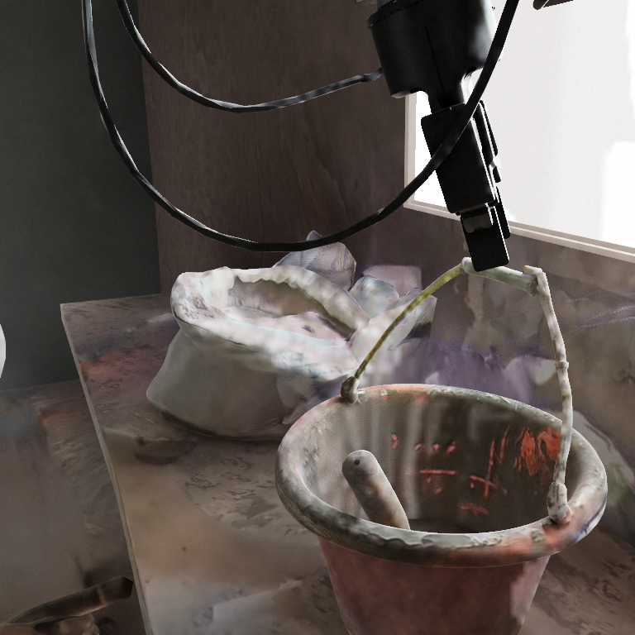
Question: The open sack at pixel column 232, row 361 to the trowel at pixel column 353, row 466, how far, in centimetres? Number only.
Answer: 43.6

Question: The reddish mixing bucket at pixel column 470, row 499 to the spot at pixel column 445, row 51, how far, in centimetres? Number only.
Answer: 52.0

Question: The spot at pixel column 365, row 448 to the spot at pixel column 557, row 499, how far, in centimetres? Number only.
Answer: 26.3

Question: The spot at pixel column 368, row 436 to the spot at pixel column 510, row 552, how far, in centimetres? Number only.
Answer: 26.7

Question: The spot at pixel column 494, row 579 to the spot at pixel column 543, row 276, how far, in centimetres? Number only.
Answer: 25.4

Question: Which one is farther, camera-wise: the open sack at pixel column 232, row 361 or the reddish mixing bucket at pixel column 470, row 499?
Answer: open sack

